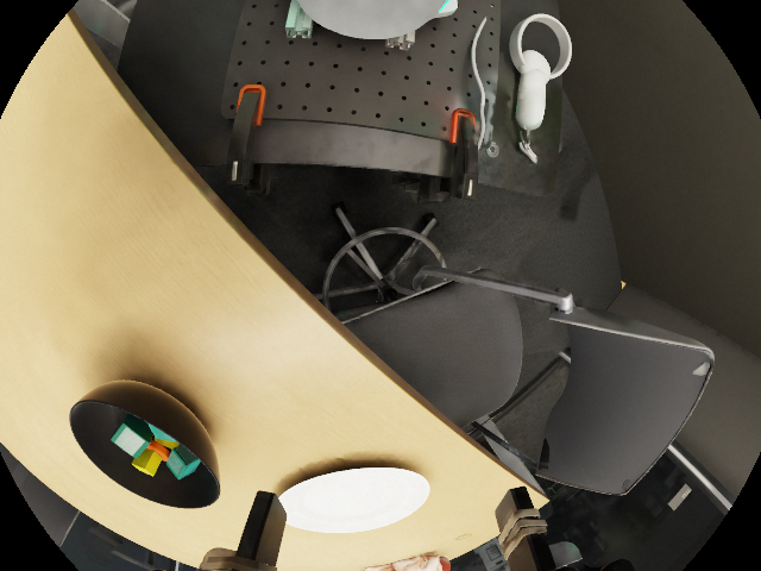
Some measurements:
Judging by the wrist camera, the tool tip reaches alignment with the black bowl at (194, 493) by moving down.
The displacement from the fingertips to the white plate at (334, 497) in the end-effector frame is 0.070m left, 0.291m down and 0.144m forward.
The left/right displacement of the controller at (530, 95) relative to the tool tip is 0.182m right.
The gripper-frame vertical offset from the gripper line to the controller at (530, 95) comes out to 0.239m up.
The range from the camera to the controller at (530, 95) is 0.265m.
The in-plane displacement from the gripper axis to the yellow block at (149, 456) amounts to 0.261m left and 0.139m down.
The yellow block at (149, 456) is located 0.303m from the end effector's fingertips.
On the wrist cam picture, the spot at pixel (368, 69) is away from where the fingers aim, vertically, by 0.238m up.
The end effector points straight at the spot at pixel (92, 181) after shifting 0.240m left and 0.141m up.
